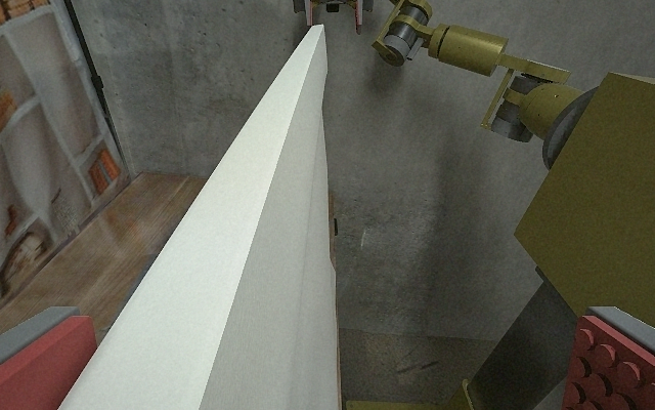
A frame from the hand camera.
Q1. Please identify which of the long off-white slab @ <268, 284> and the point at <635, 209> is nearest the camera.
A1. long off-white slab @ <268, 284>

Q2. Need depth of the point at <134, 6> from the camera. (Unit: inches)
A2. 35.5

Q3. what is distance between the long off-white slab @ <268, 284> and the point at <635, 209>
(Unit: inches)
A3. 19.2

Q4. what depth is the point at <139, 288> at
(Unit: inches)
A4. 2.5

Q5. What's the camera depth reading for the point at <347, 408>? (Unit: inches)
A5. 45.0

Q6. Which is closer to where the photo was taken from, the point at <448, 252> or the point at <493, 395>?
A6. point at <493, 395>

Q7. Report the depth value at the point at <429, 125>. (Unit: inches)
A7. 43.0

